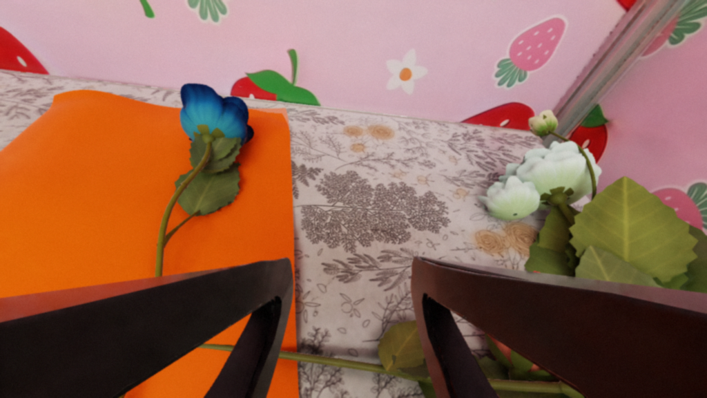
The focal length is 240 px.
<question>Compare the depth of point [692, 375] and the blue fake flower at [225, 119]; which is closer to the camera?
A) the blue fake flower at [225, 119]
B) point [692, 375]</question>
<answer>B) point [692, 375]</answer>
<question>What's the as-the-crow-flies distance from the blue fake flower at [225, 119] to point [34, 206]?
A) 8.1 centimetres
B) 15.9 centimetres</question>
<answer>B) 15.9 centimetres</answer>
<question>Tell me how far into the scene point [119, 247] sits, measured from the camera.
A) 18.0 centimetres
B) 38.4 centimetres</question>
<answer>A) 18.0 centimetres</answer>
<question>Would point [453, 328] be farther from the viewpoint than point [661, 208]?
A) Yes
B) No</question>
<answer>B) No</answer>
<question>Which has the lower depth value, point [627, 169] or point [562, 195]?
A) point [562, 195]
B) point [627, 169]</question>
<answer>A) point [562, 195]</answer>
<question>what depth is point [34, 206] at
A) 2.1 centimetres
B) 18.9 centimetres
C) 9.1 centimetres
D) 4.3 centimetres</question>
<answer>B) 18.9 centimetres</answer>
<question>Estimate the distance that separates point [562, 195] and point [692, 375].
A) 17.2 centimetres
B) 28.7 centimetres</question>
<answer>B) 28.7 centimetres</answer>
